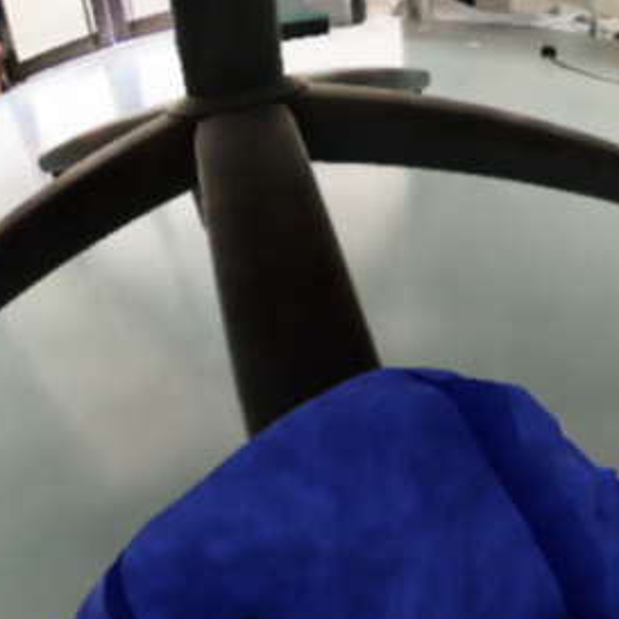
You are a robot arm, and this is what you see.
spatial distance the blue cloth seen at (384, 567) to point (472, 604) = 1.4 cm
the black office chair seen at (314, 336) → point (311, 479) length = 5.5 cm
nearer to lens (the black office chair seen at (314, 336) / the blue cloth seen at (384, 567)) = the blue cloth
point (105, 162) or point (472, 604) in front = point (472, 604)
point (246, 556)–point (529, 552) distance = 4.3 cm
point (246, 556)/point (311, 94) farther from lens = point (311, 94)
